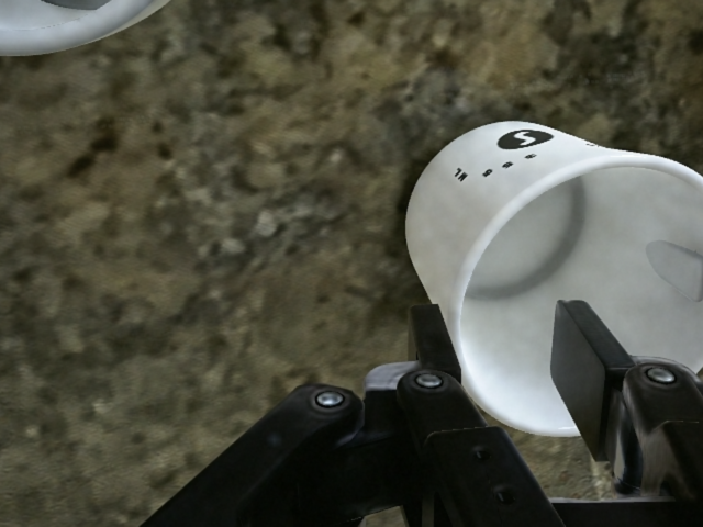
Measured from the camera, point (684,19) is 10.7 in away.
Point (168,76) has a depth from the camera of 9.7 in.
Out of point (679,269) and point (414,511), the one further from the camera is point (679,269).
